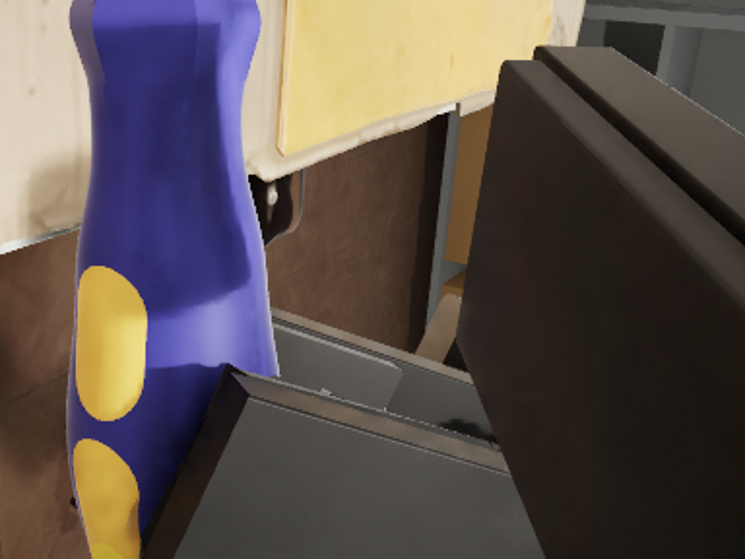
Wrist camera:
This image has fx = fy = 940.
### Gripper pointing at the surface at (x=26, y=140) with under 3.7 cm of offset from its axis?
no

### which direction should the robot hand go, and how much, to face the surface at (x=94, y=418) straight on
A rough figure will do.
left: 1 cm, then down: 3 cm

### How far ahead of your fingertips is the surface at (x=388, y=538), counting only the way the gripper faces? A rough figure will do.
1 cm

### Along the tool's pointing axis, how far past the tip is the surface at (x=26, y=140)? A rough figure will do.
16 cm

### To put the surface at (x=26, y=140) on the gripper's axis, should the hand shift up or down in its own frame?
down

